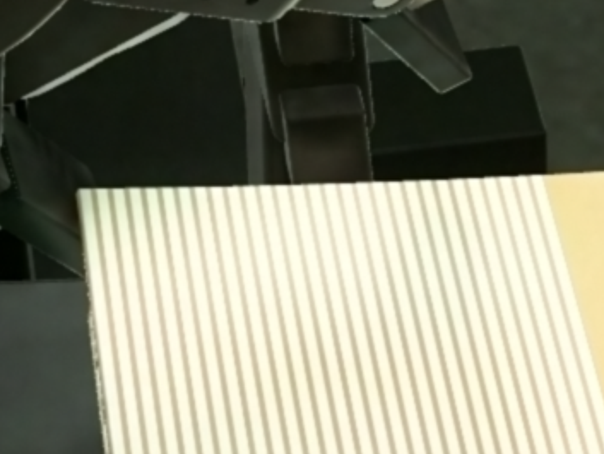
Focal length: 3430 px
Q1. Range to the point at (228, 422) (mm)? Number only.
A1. 582

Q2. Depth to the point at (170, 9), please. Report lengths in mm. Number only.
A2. 547

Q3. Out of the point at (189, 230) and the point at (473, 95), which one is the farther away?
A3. point at (473, 95)

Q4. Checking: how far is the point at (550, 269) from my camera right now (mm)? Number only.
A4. 615

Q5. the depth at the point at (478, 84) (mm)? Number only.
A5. 1689

